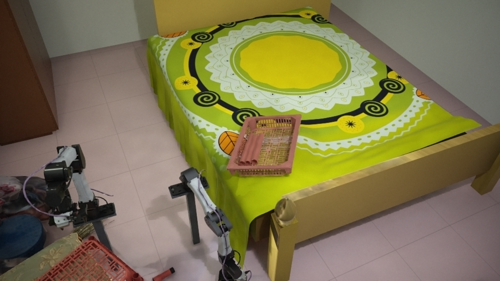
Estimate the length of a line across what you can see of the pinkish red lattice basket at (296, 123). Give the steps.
Real size: about 35.6 cm
Edges: (235, 145), (296, 145)
Size in pixels = 296 - 235 = 61 px
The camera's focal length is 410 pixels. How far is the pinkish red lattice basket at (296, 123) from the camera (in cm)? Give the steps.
Distance = focal length * real size / size in pixels = 410 * 35.6 / 61 = 239.3 cm
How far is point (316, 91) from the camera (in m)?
2.907
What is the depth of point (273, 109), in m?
2.755
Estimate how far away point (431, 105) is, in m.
2.811
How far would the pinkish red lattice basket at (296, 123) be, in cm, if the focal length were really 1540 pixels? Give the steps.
Distance = focal length * real size / size in pixels = 1540 * 35.6 / 61 = 898.8 cm
